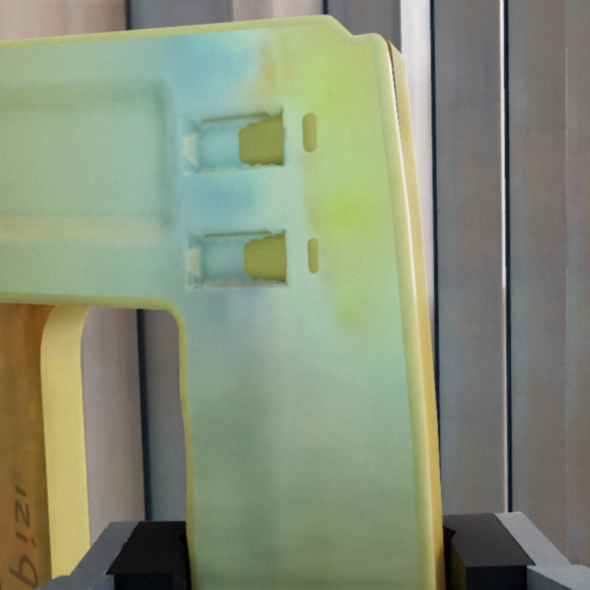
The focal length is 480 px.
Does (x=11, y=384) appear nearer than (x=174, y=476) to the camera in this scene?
Yes

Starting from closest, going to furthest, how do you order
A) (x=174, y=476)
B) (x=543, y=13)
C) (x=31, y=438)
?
(x=31, y=438) < (x=174, y=476) < (x=543, y=13)

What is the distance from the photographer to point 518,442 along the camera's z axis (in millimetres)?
1300

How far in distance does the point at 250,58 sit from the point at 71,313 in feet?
0.283

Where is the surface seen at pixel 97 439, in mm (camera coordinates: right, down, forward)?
(-250, 182, 603)

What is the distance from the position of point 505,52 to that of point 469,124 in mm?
417

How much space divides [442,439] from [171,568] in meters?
1.128

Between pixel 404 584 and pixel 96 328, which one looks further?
pixel 96 328

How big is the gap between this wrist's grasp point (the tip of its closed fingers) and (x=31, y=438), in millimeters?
106

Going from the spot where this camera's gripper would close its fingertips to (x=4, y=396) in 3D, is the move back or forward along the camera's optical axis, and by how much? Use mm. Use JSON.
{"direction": "forward", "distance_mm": 73}

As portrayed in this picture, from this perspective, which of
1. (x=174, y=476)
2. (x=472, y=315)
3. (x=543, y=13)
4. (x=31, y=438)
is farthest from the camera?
(x=543, y=13)

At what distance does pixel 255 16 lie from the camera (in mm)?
651

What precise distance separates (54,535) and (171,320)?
53.6 cm

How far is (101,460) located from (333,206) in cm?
64.2

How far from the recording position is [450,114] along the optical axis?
105.6 cm

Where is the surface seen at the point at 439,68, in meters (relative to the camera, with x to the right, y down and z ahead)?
(0.321, -0.502, 1.061)

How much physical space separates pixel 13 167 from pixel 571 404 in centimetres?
173.2

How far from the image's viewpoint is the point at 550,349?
1.257 m

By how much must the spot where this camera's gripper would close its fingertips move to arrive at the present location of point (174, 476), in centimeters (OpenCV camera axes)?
(-17.0, 20.5, 57.6)

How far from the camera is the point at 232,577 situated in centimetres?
6.9

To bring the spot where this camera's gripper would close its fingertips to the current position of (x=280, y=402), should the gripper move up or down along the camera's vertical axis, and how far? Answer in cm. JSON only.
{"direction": "up", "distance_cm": 3.1}

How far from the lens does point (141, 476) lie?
67.4cm

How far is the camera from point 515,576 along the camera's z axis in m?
0.065

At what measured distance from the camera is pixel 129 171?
0.072m

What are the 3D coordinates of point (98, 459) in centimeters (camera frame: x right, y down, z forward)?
(-24.9, 20.9, 60.5)

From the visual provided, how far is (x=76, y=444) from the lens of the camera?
0.130 m

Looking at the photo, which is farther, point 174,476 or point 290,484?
point 174,476
